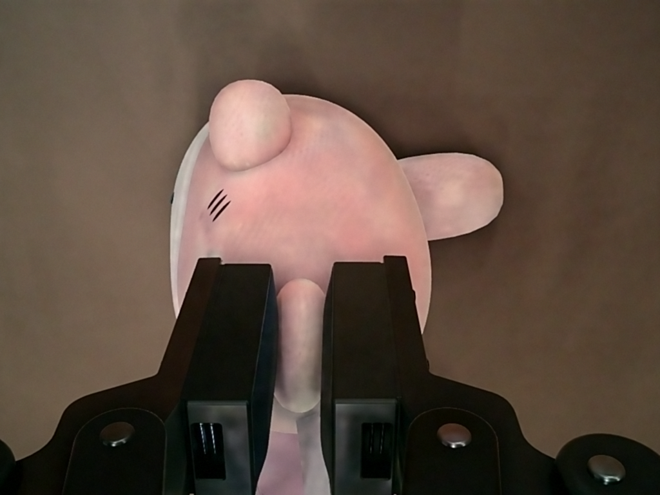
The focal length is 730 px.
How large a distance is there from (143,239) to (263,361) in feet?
0.44

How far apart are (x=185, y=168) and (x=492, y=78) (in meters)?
0.10

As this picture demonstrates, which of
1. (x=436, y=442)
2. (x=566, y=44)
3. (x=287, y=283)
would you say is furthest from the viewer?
(x=566, y=44)

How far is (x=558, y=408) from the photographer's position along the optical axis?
283mm

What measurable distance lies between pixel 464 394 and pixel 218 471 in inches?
1.62

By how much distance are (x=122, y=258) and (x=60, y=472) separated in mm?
159

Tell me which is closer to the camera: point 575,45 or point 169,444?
point 169,444

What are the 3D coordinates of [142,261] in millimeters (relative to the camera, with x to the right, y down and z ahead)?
(-64, 5, 248)

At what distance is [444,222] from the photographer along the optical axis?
0.22 meters

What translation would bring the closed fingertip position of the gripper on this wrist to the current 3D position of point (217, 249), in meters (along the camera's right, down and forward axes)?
(-0.020, -0.011, 0.015)

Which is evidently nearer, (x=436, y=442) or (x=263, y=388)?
(x=436, y=442)

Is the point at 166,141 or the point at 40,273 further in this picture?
the point at 40,273

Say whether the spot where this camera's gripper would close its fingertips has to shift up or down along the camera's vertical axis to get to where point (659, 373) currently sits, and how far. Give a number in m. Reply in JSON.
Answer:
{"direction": "down", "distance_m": 0.036}

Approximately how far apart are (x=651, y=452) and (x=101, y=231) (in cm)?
19.2

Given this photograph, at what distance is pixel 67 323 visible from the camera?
0.26 m

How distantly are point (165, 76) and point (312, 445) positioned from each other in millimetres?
118

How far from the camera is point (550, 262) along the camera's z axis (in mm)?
252

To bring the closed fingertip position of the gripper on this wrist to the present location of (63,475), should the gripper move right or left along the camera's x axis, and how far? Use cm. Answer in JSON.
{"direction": "left", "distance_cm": 2.9}

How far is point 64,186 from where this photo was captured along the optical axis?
9.24 inches

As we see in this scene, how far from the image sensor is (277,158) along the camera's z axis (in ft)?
0.57

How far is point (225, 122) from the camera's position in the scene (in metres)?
0.17

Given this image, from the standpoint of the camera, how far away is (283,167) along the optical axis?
0.559 feet

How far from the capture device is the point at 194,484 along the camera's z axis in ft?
0.38

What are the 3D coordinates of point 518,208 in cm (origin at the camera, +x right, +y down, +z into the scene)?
(6.2, -1.3, 24.2)

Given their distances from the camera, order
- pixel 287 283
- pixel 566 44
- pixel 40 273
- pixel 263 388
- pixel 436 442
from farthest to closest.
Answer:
1. pixel 40 273
2. pixel 566 44
3. pixel 287 283
4. pixel 263 388
5. pixel 436 442

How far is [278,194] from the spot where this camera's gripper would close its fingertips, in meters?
0.03

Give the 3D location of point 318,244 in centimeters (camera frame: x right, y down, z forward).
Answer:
(-0.2, -0.1, 16.1)
